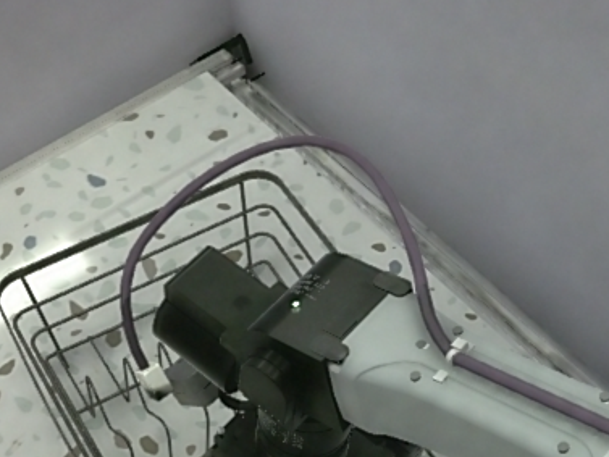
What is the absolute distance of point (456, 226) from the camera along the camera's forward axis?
130.7 cm

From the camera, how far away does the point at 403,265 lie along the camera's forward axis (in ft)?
4.159

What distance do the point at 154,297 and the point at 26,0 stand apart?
0.281 m

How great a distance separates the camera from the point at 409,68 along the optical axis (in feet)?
4.033

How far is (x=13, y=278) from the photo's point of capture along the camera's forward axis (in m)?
1.130

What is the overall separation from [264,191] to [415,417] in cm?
65.1

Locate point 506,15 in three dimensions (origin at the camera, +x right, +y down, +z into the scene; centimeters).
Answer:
(15.2, -16.0, 107.7)

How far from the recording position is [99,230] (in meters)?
1.304

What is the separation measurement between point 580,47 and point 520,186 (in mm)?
186

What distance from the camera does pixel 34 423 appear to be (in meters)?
1.175

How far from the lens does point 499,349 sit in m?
0.689

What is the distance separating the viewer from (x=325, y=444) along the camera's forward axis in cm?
81.3

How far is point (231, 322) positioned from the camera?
79.5 cm

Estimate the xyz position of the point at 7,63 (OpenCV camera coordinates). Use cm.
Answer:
(-26.4, -14.6, 129.6)

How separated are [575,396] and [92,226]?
728 mm

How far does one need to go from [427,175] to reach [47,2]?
0.370 meters

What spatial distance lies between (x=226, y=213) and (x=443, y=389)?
0.655 m

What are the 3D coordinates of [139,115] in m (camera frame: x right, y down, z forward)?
(-0.158, -0.109, 1.394)
